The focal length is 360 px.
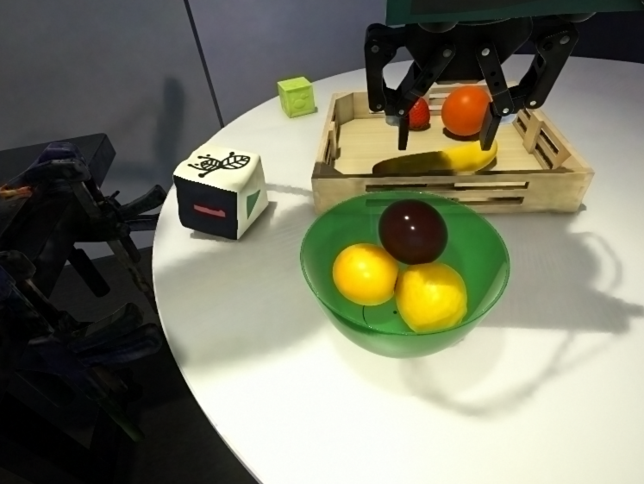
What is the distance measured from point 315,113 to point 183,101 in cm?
78.5

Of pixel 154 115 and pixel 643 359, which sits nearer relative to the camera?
pixel 643 359

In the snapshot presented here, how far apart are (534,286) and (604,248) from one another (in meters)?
0.099

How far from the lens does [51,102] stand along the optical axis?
3.845 ft

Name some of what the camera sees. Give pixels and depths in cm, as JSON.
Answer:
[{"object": "yellow orange peach", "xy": [378, 277], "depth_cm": 28.7}, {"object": "orange fruit", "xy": [457, 110], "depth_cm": 51.0}, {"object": "yellow lemon", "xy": [419, 285], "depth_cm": 27.9}, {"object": "dark purple plum", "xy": [413, 229], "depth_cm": 28.4}, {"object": "light green cube", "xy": [291, 103], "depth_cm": 66.4}]

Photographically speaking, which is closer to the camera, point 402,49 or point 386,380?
point 386,380

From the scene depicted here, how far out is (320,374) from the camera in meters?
0.288

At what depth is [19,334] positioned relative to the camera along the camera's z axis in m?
0.335

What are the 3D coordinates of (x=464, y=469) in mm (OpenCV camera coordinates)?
(92, 146, 230)

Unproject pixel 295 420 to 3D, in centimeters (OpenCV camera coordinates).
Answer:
(-2.0, 13.1, 26.4)

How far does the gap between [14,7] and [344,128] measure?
1.092 m

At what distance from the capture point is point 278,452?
0.816ft

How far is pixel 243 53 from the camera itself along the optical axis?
1.209 m

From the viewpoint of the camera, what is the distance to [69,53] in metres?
1.103

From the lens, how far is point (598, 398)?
0.254 meters

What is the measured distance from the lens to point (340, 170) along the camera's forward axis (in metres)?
0.512

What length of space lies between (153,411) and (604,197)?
1.176 meters

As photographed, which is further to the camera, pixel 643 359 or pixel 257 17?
pixel 257 17
